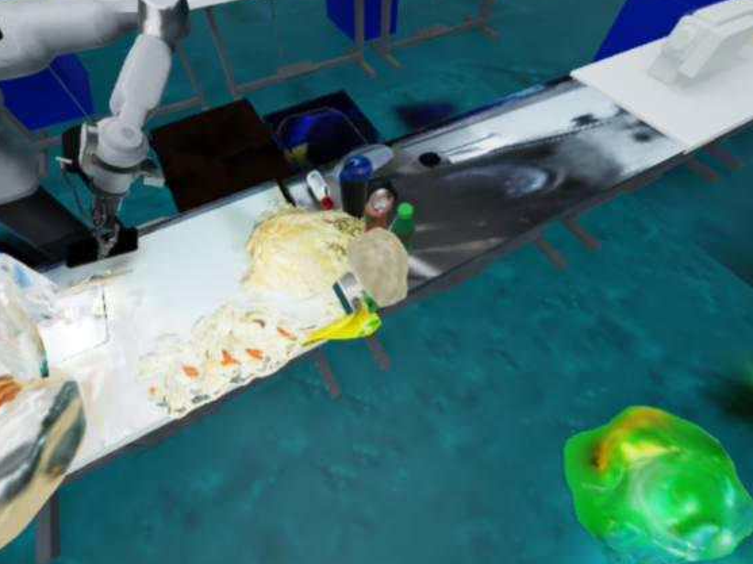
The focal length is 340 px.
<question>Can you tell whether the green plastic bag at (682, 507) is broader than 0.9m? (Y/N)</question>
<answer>N</answer>
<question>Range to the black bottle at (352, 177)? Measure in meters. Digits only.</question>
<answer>0.811</answer>
